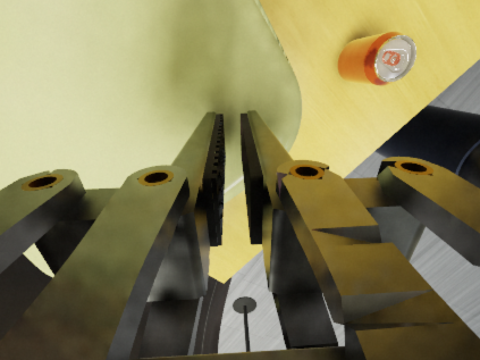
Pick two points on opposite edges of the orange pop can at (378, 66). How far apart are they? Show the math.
Real size ≈ 6.7 cm
Edge pixels: (371, 36), (383, 86)
Apparent size = √((383 - 371)² + (86 - 36)²) = 51 px
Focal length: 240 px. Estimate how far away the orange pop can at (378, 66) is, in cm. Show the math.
Distance = focal length × real size / apparent size = 240 × 6.7 / 51 = 31.5 cm
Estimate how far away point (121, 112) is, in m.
0.12
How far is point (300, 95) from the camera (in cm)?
11.4
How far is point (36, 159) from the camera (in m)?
0.13
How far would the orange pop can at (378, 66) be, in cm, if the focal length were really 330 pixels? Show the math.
Distance = focal length × real size / apparent size = 330 × 6.7 / 51 = 43.4 cm
